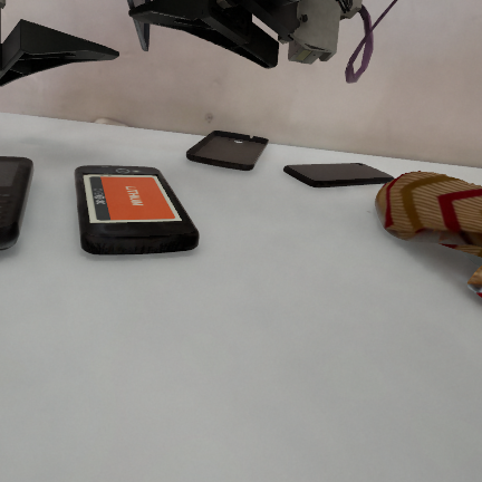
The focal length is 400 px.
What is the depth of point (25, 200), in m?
0.240
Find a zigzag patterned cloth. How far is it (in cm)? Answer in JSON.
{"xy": [481, 230], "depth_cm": 22.5}
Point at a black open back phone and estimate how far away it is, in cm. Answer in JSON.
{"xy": [148, 239], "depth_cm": 22.1}
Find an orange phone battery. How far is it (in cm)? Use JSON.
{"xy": [108, 193], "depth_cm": 26.9}
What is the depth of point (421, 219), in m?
0.262
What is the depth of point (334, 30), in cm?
33.7
